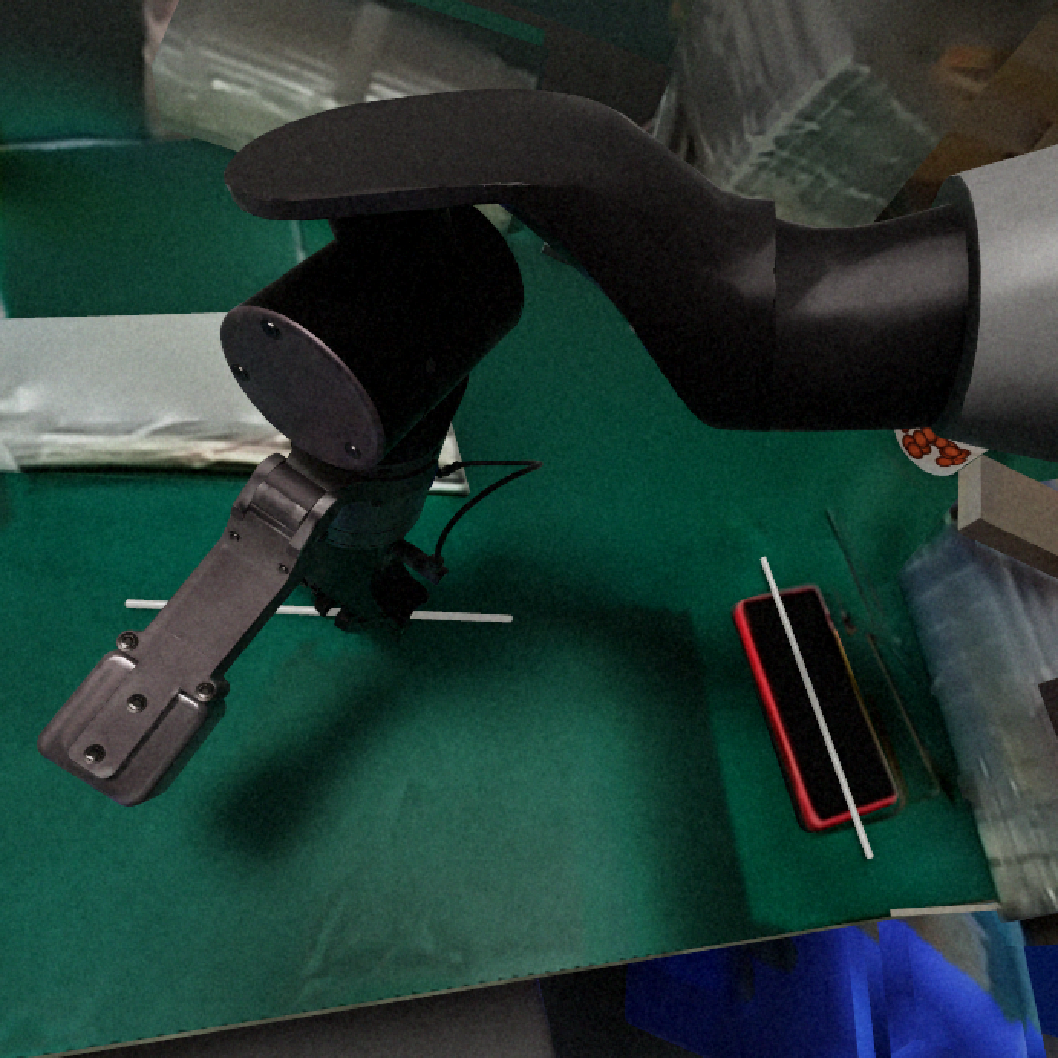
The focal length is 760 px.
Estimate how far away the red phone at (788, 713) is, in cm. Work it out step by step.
Physical span ≈ 16.4 cm
Endpoints: (750, 597), (827, 828)
Apparent span = sqrt((827 - 750)^2 + (828 - 597)^2) = 243 px
Depth = focal length * physical span / apparent span = 760 * 16.4 / 243 = 51.3 cm
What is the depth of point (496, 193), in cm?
17.6
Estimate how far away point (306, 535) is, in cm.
26.6
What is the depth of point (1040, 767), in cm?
50.6
